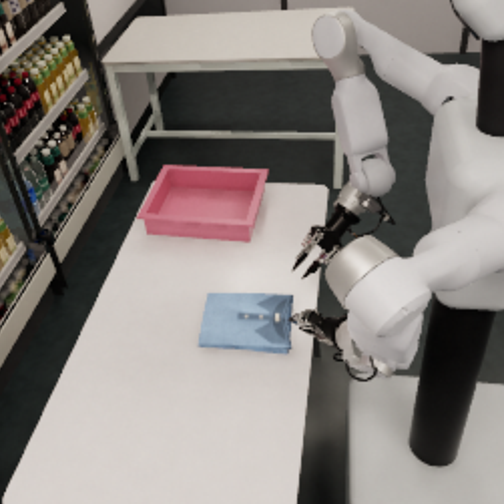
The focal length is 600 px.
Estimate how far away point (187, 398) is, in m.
1.358
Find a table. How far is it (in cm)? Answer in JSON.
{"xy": [155, 43], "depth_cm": 308.1}
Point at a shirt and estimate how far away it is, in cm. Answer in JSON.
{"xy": [256, 312], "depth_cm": 149.8}
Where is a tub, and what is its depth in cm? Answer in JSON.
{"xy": [197, 189], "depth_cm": 198.3}
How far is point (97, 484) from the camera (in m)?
1.226
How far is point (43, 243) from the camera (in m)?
2.533
